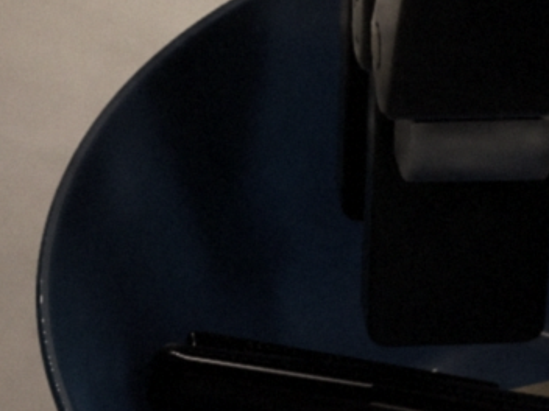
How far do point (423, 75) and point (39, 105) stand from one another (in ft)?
0.632

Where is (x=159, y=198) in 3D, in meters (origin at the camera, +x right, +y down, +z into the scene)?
(-0.015, -0.001, 0.493)

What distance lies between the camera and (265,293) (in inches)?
20.13

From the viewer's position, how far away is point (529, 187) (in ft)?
1.497

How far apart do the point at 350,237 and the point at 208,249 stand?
0.093 feet

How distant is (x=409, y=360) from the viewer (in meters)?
0.531

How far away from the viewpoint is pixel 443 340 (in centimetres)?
46.6

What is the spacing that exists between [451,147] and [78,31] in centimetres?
18.6

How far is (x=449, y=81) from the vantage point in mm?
416

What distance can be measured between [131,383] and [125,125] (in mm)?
34

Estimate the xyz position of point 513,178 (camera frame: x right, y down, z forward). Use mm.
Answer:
(28, -3, 444)

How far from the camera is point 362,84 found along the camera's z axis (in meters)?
0.482

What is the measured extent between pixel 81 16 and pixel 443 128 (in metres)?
0.190

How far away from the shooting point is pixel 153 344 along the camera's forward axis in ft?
1.595

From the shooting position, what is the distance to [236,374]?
18.56 inches

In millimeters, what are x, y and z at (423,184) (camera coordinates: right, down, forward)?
(18, -2, 455)

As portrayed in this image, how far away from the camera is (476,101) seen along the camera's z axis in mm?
420

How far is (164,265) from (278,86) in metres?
0.034
